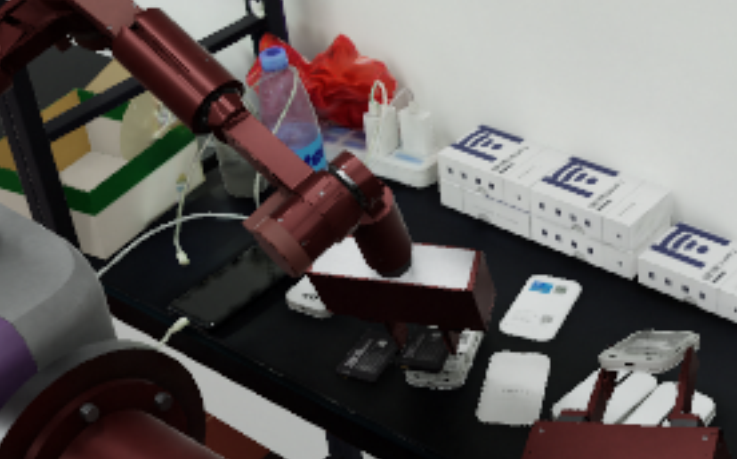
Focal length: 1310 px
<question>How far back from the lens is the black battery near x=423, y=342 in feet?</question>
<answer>I'd estimate 4.4 feet.</answer>
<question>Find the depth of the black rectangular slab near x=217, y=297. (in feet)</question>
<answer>About 5.0 feet.</answer>
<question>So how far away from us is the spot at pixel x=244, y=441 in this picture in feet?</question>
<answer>Around 8.4 feet.</answer>
